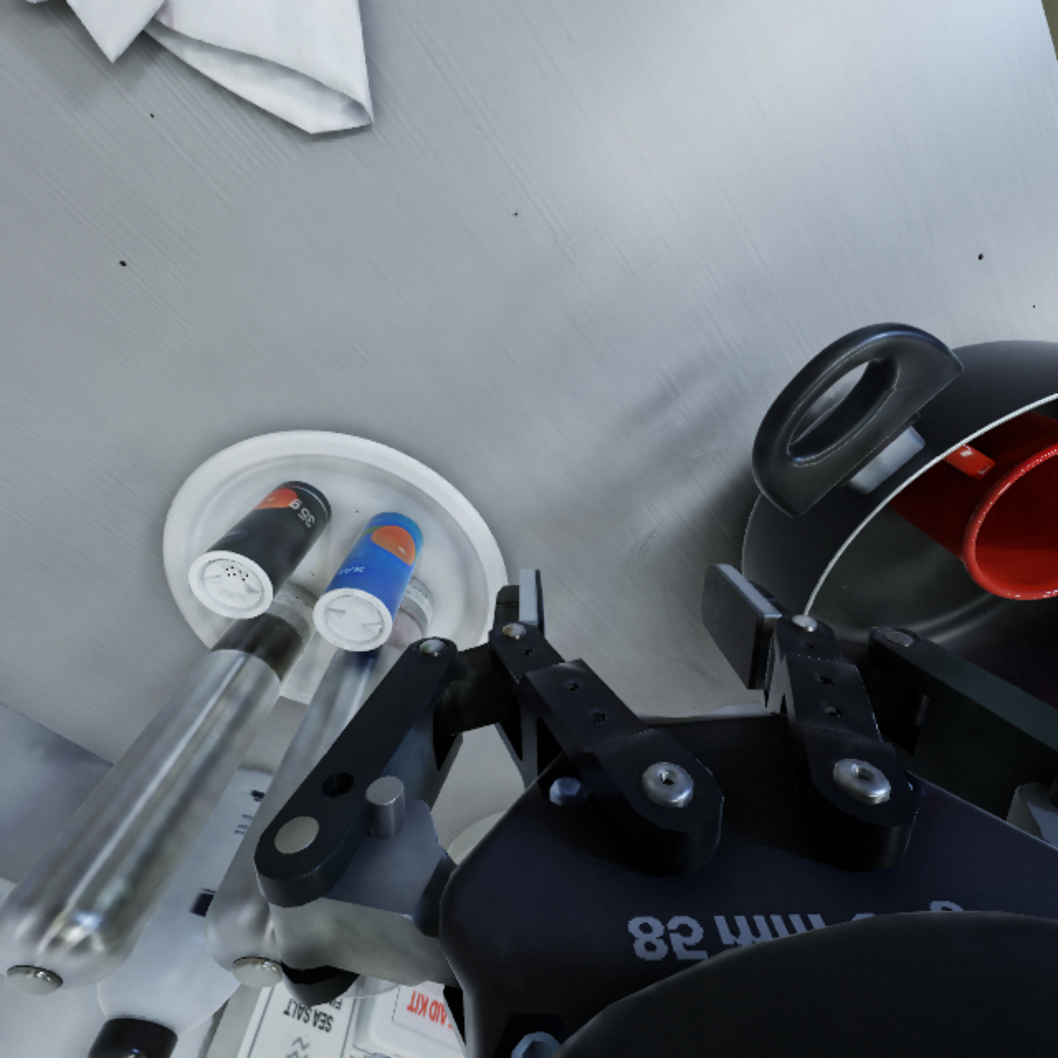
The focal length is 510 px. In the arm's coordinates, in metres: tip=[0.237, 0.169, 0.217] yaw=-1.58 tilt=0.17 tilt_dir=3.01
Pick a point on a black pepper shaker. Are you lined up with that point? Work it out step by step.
Black pepper shaker: pixel (296, 521)
Spot straight below the gripper: (579, 434)
Error right in the picture ≈ -0.164 m
Error up in the picture ≈ -0.036 m
Picture right, in the arm's axes = (cos(yaw), sin(yaw)) = (cos(-1.58), sin(-1.58)) = (-0.009, -1.000)
Picture up, in the arm's axes = (-sin(yaw), cos(yaw)) = (1.000, -0.009)
Move = error right · picture right + error up · picture up = -0.164 · (-0.009, -1.000) + (-0.036) · (1.000, -0.009) = (-0.035, 0.164) m
Target = tip + move = (0.237, 0.169) + (-0.035, 0.164) = (0.202, 0.333) m
Distance to move = √((-0.035)² + 0.164²) = 0.168 m
Lined up (within 0.02 m)? 0.168 ≥ 0.02, so no
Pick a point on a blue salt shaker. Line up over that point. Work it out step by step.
Blue salt shaker: pixel (379, 572)
Spot straight below the gripper: (579, 434)
Error right in the picture ≈ -0.112 m
Error up in the picture ≈ -0.053 m
Picture right, in the arm's axes = (cos(yaw), sin(yaw)) = (cos(-1.58), sin(-1.58)) = (-0.009, -1.000)
Picture up, in the arm's axes = (-sin(yaw), cos(yaw)) = (1.000, -0.009)
Move = error right · picture right + error up · picture up = -0.112 · (-0.009, -1.000) + (-0.053) · (1.000, -0.009) = (-0.052, 0.112) m
Target = tip + move = (0.237, 0.169) + (-0.052, 0.112) = (0.185, 0.281) m
Distance to move = √((-0.052)² + 0.112²) = 0.123 m
Already lined up (within 0.02 m)? 0.123 ≥ 0.02, so no
